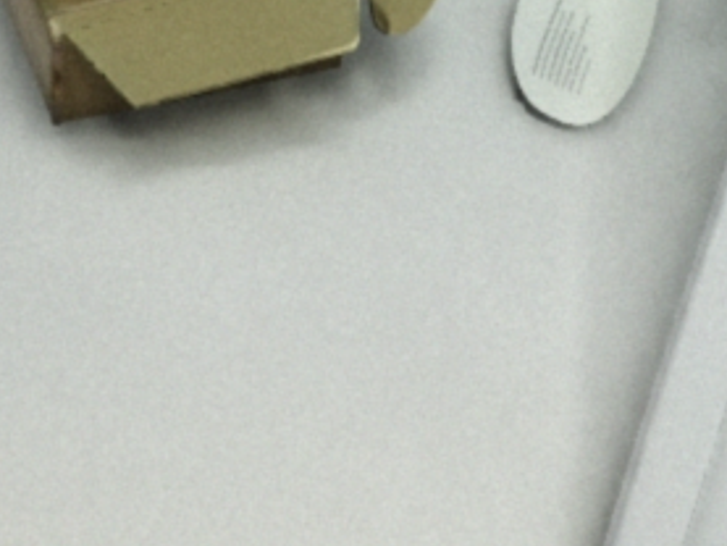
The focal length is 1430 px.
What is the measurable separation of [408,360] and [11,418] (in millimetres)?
140

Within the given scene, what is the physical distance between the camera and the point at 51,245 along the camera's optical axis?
516 mm

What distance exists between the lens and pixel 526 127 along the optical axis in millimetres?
595

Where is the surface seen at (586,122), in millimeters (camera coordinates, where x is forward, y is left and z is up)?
(598, -94, 63)

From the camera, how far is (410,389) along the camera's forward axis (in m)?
0.51

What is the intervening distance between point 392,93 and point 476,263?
89 millimetres

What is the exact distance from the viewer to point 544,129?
59.6cm

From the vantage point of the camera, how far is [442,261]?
1.790ft

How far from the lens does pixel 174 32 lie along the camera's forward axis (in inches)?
20.38

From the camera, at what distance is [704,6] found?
66.2 centimetres

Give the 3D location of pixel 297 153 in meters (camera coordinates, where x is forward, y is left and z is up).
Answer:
(0.563, 0.026, 0.047)

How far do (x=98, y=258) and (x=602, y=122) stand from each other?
224 millimetres

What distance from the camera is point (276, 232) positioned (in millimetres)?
538

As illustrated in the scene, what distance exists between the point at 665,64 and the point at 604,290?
5.30 inches

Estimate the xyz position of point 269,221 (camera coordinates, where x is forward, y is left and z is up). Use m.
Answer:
(0.540, 0.035, 0.019)

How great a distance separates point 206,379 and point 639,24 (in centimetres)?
27.3

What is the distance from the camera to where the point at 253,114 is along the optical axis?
1.870 ft
